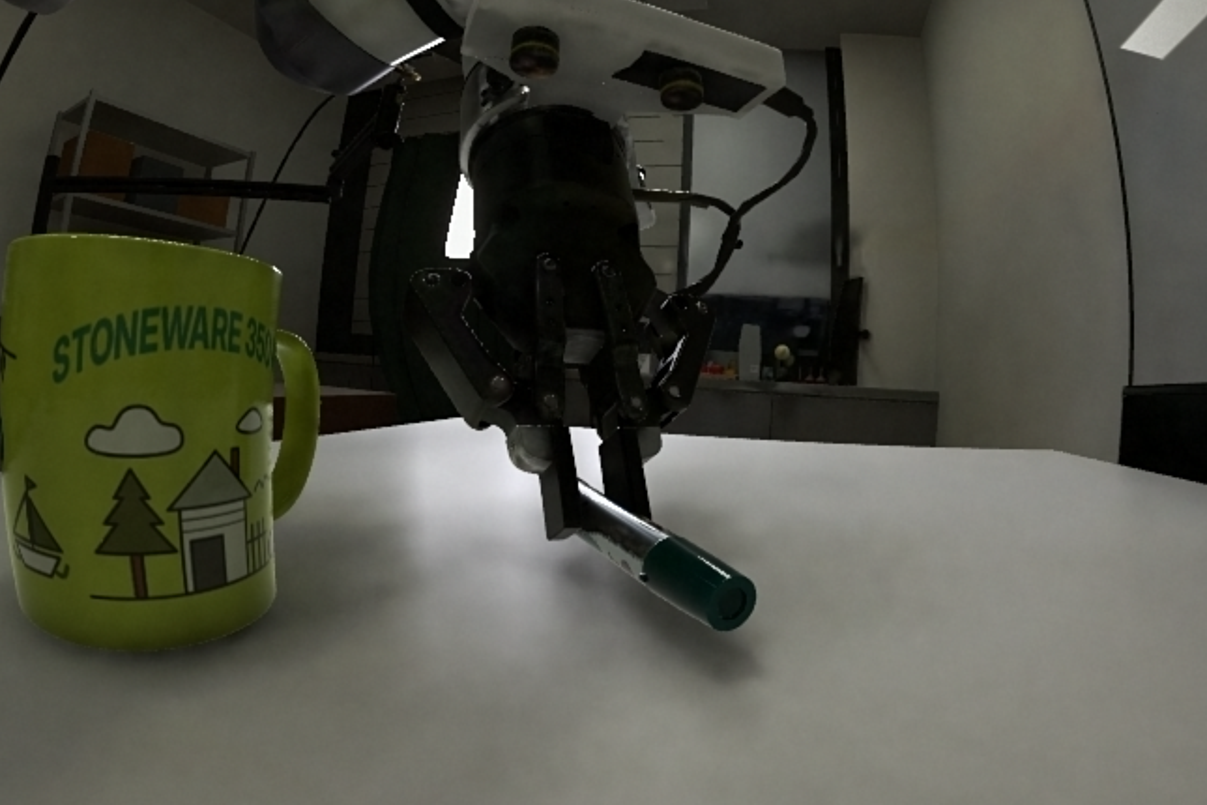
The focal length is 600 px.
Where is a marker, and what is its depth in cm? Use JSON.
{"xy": [612, 519], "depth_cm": 18.3}
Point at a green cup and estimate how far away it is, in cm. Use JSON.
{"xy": [101, 467], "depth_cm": 9.6}
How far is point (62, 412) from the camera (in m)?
0.09
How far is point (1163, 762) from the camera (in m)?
0.06
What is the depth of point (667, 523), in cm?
28.8
